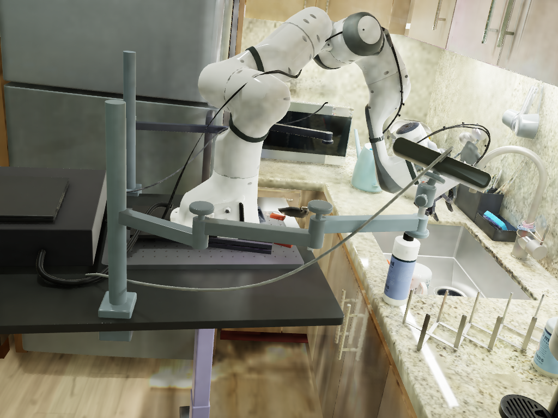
| direct distance the white bottle at [396, 275]–the dark grey rectangular slab at [44, 202] | 0.8 meters |
| the spot at [292, 142] distance from viewpoint | 2.3 meters |
| nearer of the spot at [377, 111] and the metal dish rack at [423, 337] | the metal dish rack at [423, 337] |
| depth at the cupboard door at [359, 372] | 1.6 meters |
